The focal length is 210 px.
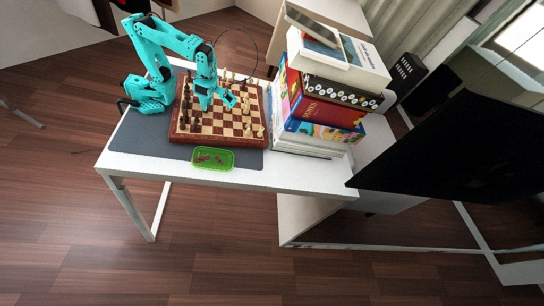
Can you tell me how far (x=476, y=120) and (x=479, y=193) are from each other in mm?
480

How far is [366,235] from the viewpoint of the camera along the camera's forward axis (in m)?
1.454

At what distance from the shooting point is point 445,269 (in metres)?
1.490

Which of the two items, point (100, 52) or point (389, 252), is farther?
point (100, 52)

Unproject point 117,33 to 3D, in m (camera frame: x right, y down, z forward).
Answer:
(-0.957, -0.740, 1.277)

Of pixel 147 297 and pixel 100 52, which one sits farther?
pixel 100 52

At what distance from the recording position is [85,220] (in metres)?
1.020

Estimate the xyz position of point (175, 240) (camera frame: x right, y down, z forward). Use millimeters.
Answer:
(-511, 463, 1084)

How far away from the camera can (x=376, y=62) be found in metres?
0.511

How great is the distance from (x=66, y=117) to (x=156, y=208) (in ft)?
2.796

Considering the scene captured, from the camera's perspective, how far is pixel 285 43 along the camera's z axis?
186.3cm

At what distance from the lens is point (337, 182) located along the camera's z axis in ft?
2.203

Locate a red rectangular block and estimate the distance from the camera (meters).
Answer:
[301,105], 0.519 meters

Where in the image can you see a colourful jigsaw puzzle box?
[340,136]

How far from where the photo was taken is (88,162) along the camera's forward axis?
3.862ft

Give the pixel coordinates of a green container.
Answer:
(225, 157)

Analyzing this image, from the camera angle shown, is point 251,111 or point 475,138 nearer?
point 475,138

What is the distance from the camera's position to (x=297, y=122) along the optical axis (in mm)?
552

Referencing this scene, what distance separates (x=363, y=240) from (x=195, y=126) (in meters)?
1.374

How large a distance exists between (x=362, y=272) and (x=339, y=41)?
135.4cm
